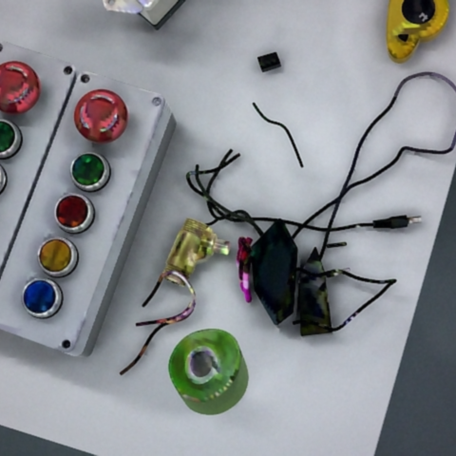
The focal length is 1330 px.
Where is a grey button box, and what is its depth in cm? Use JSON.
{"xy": [56, 260], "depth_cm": 96.7}
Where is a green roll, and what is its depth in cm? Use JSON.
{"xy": [206, 384], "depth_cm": 94.4}
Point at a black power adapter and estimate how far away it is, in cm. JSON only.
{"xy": [273, 257], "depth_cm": 99.0}
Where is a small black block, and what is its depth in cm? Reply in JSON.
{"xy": [271, 58], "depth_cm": 104.0}
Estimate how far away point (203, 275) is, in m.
1.028
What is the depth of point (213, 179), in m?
1.035
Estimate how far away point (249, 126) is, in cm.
104.3
